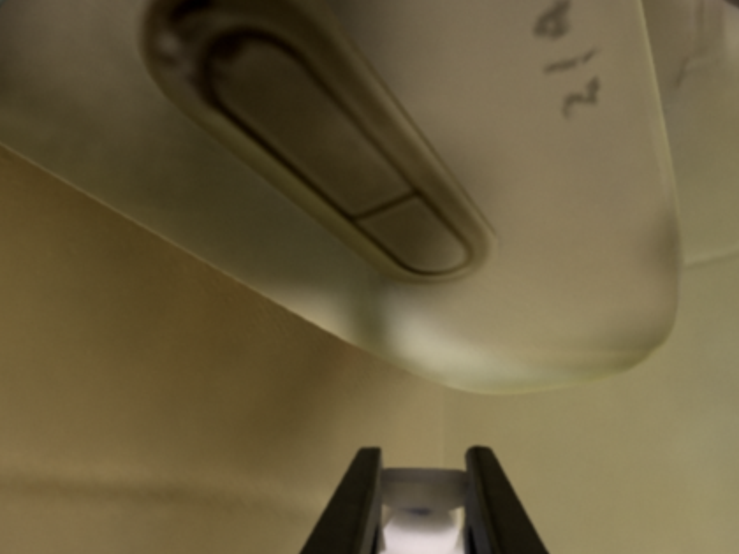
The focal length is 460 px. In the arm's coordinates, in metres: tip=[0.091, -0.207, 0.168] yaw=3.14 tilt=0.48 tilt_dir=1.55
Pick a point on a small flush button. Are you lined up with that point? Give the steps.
Small flush button: pixel (424, 248)
Going straight down, the gripper lands at: (430, 216)
Offset right in the image ~ -0.001 m
Offset up in the image ~ -0.016 m
Image right, in the arm's axes = (cos(yaw), sin(yaw)) = (cos(3.14), sin(3.14)) = (-1.000, 0.002)
Image up, in the arm's axes = (-sin(yaw), cos(yaw)) = (-0.002, -1.000)
Move = offset right * image right + offset up * image up = -0.001 * (-1.000, 0.002) + (-0.016) * (-0.002, -1.000) = (0.001, 0.016) m
Goal = tip + move = (0.091, -0.207) + (0.001, 0.016) = (0.092, -0.191) m
Length of the move = sqrt(0.001**2 + 0.016**2) = 0.016 m
Lined up (within 0.02 m)? 0.016 < 0.02, so yes
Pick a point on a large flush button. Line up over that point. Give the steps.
Large flush button: pixel (256, 94)
Going straight down, the gripper lands at: (430, 216)
Offset right in the image ~ -0.040 m
Offset up in the image ~ 0.039 m
Image right, in the arm's axes = (cos(yaw), sin(yaw)) = (cos(3.14), sin(3.14)) = (-1.000, 0.002)
Image up, in the arm's axes = (-sin(yaw), cos(yaw)) = (-0.002, -1.000)
Move = offset right * image right + offset up * image up = -0.040 * (-1.000, 0.002) + 0.039 * (-0.002, -1.000) = (0.040, -0.039) m
Goal = tip + move = (0.091, -0.207) + (0.040, -0.039) = (0.131, -0.246) m
Length of the move = sqrt(0.040**2 + (-0.039)**2) = 0.056 m
Already lined up (within 0.02 m)? 0.056 >= 0.02, so no
